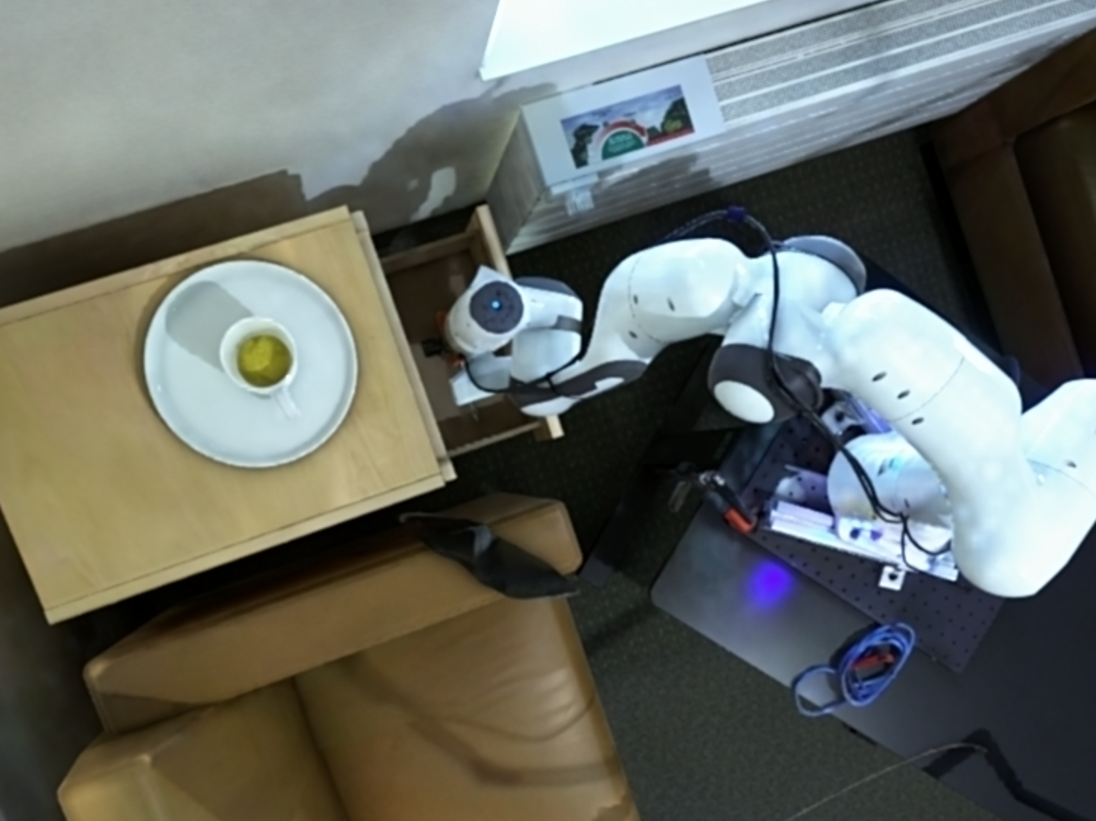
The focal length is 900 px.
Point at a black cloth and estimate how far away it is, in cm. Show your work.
Location: (478, 546)
Opposite edges: (414, 513), (556, 597)
Size in pixels = sqrt((556 - 414)**2 + (597 - 513)**2) = 165 px
Real size ~ 24.1 cm
Depth = focal length * real size / size in pixels = 900 * 24.1 / 165 = 131.5 cm
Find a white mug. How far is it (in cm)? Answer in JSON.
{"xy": [228, 342], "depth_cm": 109.6}
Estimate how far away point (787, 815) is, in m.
2.203
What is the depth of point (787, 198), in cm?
206.0
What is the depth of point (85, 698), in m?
1.692
